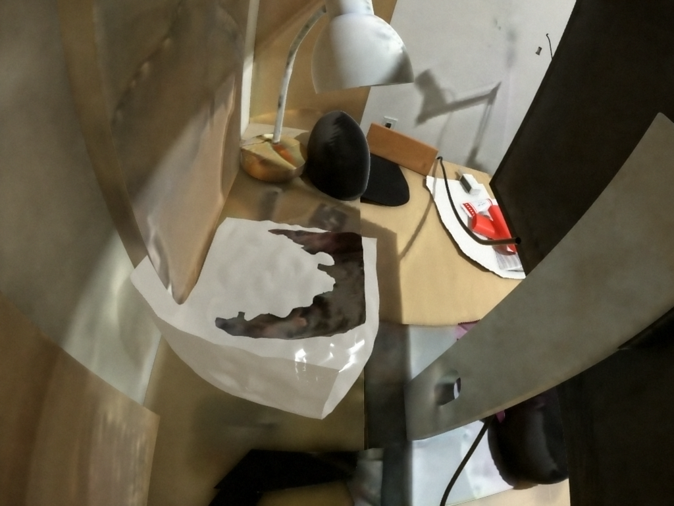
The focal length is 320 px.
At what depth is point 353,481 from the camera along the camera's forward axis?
0.880 ft

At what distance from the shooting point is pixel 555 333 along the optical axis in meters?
0.15

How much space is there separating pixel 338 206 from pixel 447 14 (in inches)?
44.32

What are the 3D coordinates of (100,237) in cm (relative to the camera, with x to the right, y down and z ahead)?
(-17.2, -1.1, 18.7)

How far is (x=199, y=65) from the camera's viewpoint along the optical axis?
0.790ft

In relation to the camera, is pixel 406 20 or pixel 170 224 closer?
pixel 170 224

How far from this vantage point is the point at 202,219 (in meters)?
0.37

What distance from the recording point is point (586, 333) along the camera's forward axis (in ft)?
0.41

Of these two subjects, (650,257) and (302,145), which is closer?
(650,257)

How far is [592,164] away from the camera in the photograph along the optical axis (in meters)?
0.18

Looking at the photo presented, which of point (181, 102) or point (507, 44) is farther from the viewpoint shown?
point (507, 44)

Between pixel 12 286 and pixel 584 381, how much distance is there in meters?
0.35

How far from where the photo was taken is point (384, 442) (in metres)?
0.31

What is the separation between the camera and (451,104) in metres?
1.34

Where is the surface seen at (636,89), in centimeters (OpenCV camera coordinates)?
(20.7, -11.3, 12.9)

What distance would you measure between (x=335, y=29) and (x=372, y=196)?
33.5cm

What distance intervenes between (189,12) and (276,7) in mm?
367
